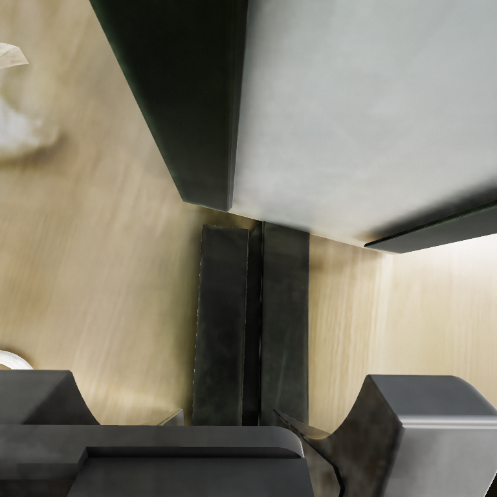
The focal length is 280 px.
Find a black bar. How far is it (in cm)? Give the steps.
Pixel: (230, 369)
Opposite edges: (196, 323), (308, 323)
Apparent size = 308 - 196 = 112 px
Physical size ~ 6.4 cm
Distance = focal length * physical size / apparent size = 280 * 6.4 / 112 = 16.0 cm
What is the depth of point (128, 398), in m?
0.154
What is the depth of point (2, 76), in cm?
17.7
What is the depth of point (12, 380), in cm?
4.6
